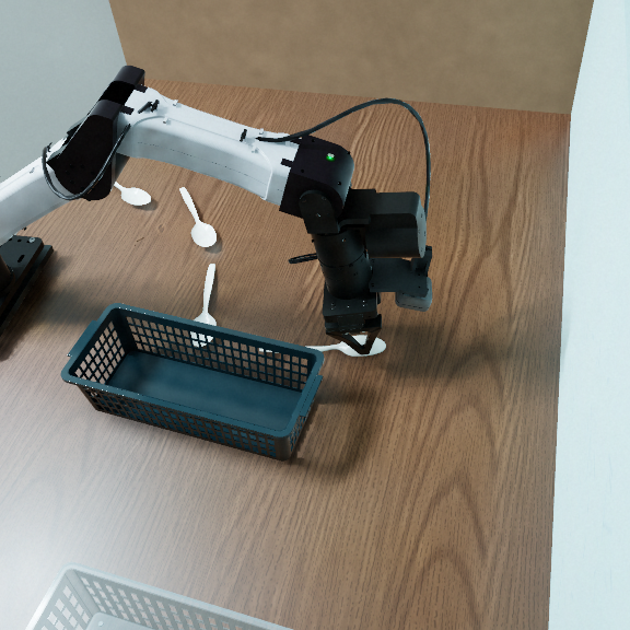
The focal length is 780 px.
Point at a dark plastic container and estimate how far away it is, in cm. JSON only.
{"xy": [232, 398], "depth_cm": 98.6}
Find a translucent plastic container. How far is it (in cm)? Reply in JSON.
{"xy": [70, 571], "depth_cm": 75.3}
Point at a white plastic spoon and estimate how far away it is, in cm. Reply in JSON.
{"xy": [207, 236], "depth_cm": 119.0}
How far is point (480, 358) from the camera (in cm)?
101.5
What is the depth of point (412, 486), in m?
0.90
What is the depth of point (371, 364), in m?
1.01
